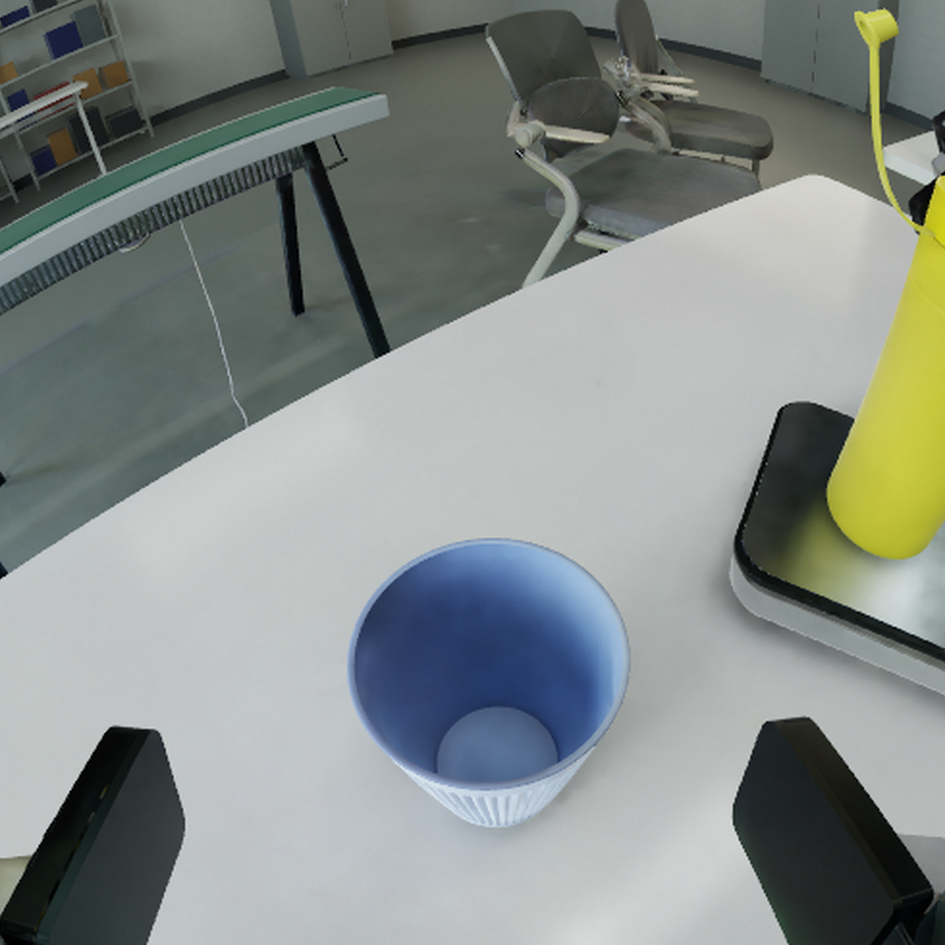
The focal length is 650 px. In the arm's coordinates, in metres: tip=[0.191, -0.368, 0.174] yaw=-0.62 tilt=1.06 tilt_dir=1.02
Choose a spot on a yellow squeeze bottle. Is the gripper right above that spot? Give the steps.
Yellow squeeze bottle: pixel (932, 365)
Spot straight below the gripper: (494, 880)
Gap right in the picture ≈ 0.181 m
Gap up in the picture ≈ 0.123 m
Picture right, in the arm's axes = (cos(yaw), sin(yaw)) = (cos(-0.62), sin(-0.62)) = (0.814, -0.581)
Picture up, in the arm's axes = (-sin(yaw), cos(yaw)) = (0.581, 0.814)
Move = gap right × picture right + gap up × picture up = 0.181 × (0.814, -0.581) + 0.123 × (0.581, 0.814) = (0.219, -0.005) m
New position = tip + move = (0.191, -0.368) + (0.219, -0.005) = (0.410, -0.373) m
Length of the move = √(0.219² + (-0.005)²) = 0.219 m
Lined up (within 0.02 m)? 0.219 ≥ 0.02, so no
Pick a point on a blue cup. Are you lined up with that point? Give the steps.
Blue cup: pixel (544, 662)
Spot straight below the gripper: (494, 880)
Gap right in the picture ≈ 0.025 m
Gap up in the picture ≈ 0.075 m
Picture right, in the arm's axes = (cos(yaw), sin(yaw)) = (cos(-0.62), sin(-0.62)) = (0.814, -0.581)
Picture up, in the arm's axes = (-sin(yaw), cos(yaw)) = (0.581, 0.814)
Move = gap right × picture right + gap up × picture up = 0.025 × (0.814, -0.581) + 0.075 × (0.581, 0.814) = (0.064, 0.047) m
New position = tip + move = (0.191, -0.368) + (0.064, 0.047) = (0.255, -0.321) m
Length of the move = √(0.064² + 0.047²) = 0.079 m
Lined up (within 0.02 m)? 0.079 ≥ 0.02, so no
